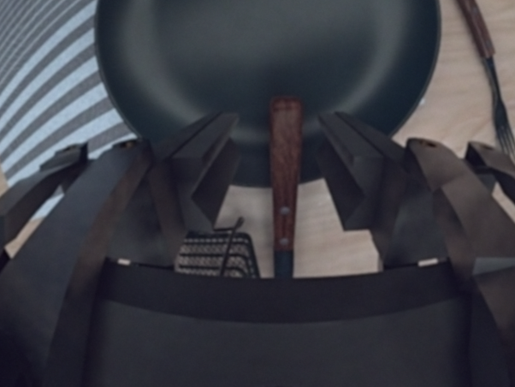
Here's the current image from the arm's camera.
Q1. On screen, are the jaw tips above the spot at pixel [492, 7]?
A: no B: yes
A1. A: no

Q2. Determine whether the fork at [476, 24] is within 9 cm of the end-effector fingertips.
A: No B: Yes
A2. A: No

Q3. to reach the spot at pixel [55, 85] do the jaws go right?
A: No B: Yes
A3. A: No

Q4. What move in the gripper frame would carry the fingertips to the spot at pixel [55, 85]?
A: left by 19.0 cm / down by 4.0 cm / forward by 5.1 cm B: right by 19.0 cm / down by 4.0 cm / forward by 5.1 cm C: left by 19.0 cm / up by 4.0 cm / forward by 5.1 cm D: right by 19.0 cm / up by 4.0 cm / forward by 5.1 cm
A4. C: left by 19.0 cm / up by 4.0 cm / forward by 5.1 cm

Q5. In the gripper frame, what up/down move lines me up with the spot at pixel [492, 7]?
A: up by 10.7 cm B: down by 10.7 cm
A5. A: up by 10.7 cm

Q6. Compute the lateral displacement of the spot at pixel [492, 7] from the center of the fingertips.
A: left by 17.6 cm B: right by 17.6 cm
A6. B: right by 17.6 cm

